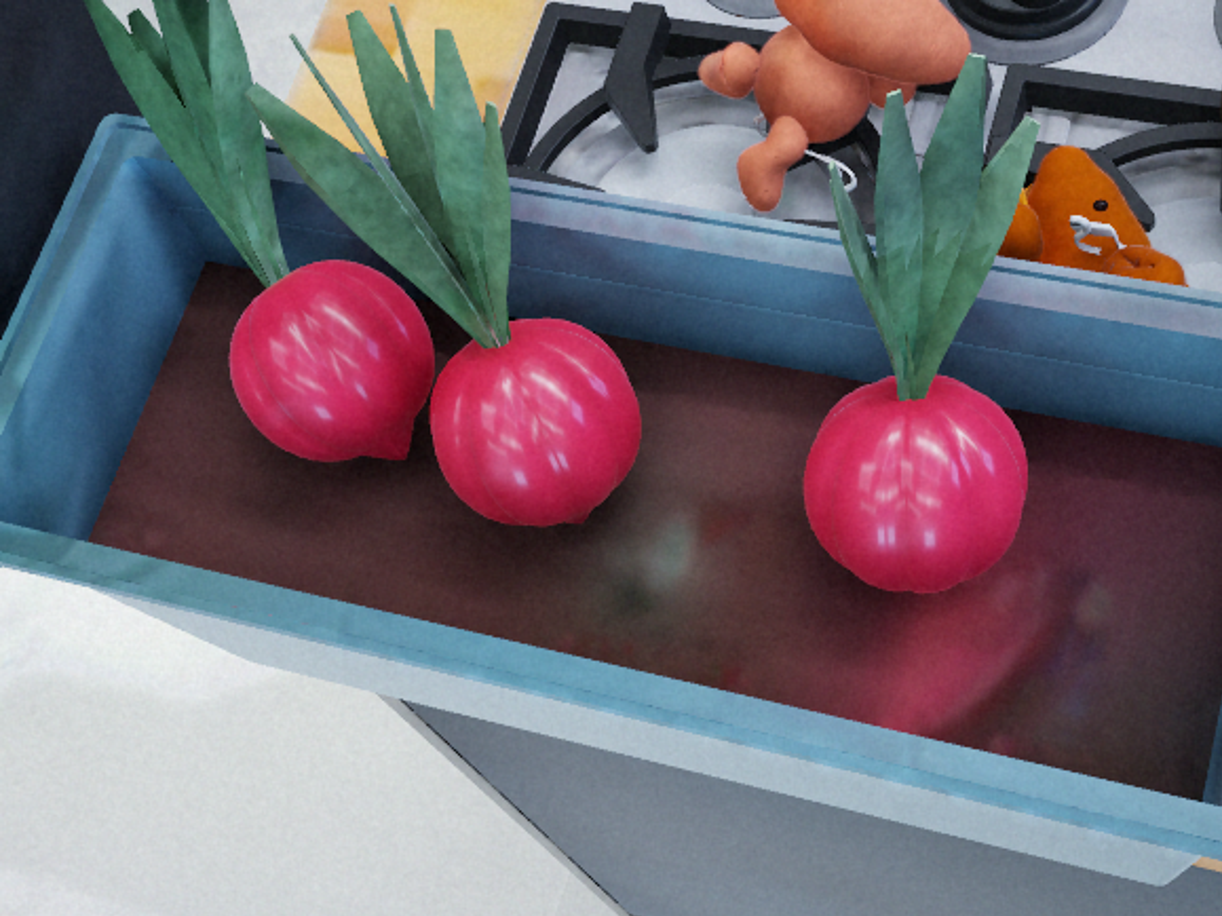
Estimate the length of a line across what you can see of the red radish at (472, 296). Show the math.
Physical span ~ 9.1 cm
Edge pixels: (360, 82), (588, 516)
Apparent span = sqrt((588 - 360)**2 + (516 - 82)**2) = 490 px
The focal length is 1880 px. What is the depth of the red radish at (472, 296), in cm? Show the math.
Depth = focal length * physical span / apparent span = 1880 * 9.1 / 490 = 34.9 cm
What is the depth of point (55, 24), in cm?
39.4
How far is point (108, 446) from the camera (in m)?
0.407
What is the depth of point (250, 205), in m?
0.372
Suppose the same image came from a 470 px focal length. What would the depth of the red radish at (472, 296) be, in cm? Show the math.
Depth = focal length * physical span / apparent span = 470 * 9.1 / 490 = 8.7 cm
